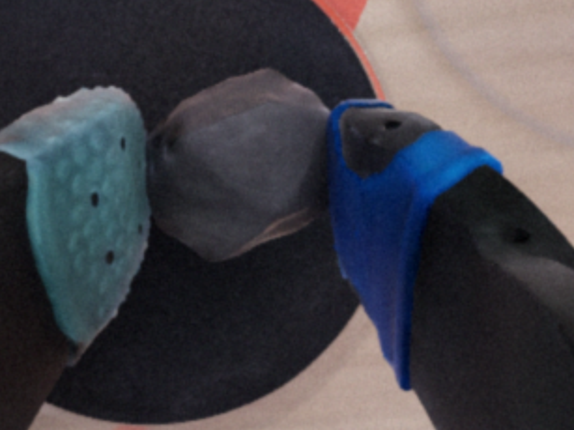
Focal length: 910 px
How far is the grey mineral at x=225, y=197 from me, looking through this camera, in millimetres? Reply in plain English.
110 mm from the camera.
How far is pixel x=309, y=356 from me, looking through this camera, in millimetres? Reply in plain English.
162 mm from the camera.
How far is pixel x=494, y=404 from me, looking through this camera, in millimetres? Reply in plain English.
82 mm from the camera.
